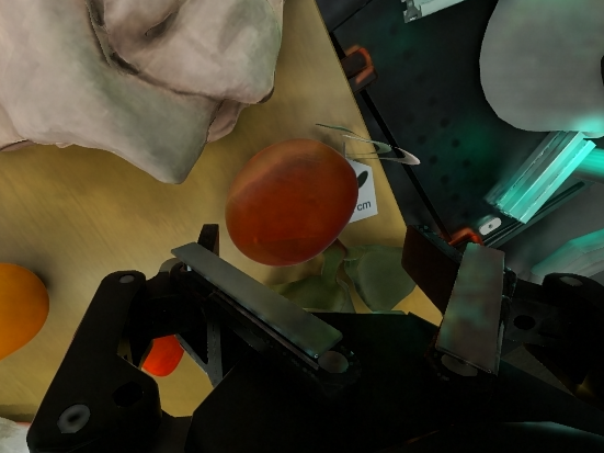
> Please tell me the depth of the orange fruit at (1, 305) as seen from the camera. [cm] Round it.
That's 17 cm.
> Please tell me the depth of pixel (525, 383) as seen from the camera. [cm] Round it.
9 cm from the camera.
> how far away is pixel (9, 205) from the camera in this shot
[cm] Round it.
20 cm.
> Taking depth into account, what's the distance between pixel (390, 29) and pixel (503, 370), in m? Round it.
Close to 0.29 m.
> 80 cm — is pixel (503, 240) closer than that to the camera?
yes
